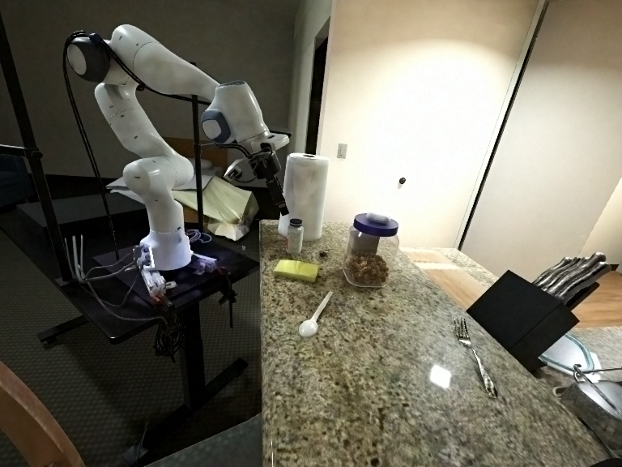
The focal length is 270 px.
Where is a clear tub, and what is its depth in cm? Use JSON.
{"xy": [363, 258], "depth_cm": 66.4}
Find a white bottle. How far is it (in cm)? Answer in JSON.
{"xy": [296, 237], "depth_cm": 80.6}
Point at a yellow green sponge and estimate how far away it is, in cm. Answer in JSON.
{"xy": [283, 270], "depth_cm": 70.9}
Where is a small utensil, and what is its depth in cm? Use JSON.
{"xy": [493, 393], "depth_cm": 44.6}
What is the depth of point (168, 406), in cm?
129.6
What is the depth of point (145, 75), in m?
0.698
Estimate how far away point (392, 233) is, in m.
0.651
